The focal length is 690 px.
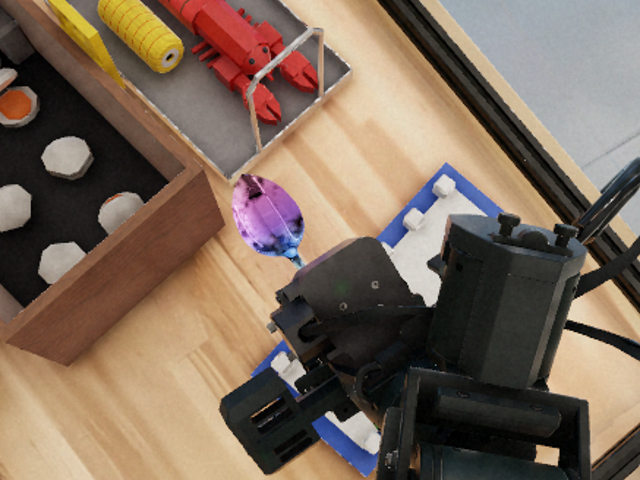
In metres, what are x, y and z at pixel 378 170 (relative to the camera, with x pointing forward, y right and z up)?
(0.577, 0.050, 0.054)

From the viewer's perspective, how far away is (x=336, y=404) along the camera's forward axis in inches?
15.33

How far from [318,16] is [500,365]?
0.430 m

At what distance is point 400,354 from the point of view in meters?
0.336

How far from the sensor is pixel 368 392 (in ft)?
1.095

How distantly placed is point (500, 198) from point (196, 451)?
31.3 centimetres

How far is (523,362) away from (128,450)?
0.345 meters

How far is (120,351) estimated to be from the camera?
52.9cm

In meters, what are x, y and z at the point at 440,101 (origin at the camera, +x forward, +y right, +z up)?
(0.596, 0.102, 0.112)

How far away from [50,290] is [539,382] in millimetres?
299

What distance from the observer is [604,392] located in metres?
0.518

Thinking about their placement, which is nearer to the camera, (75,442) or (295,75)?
(75,442)

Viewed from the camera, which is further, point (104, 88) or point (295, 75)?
point (295, 75)

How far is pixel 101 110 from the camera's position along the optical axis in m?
0.565

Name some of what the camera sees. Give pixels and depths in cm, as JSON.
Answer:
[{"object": "lobster", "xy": [227, 37], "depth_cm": 57.6}, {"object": "open clam", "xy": [21, 106], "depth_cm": 56.9}, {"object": "corn cob", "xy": [161, 41], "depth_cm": 57.1}]

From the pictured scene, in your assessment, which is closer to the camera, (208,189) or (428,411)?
(428,411)

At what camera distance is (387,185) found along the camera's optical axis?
57.3 cm

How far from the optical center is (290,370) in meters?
0.513
